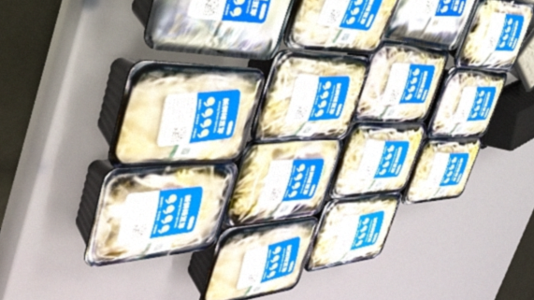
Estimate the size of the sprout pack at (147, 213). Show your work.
Real span: about 17.3 cm
Edges: (77, 212), (224, 216)
Apparent span = sqrt((224 - 77)^2 + (216 - 212)^2) = 147 px
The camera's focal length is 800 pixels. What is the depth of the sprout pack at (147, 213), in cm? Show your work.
Depth = focal length * real span / apparent span = 800 * 17.3 / 147 = 94.1 cm
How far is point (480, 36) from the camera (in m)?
1.23
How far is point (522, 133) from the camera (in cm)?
148.8
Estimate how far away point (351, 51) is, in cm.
104.4
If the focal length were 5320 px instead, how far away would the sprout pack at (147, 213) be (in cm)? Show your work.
Depth = focal length * real span / apparent span = 5320 * 17.3 / 147 = 626.1 cm
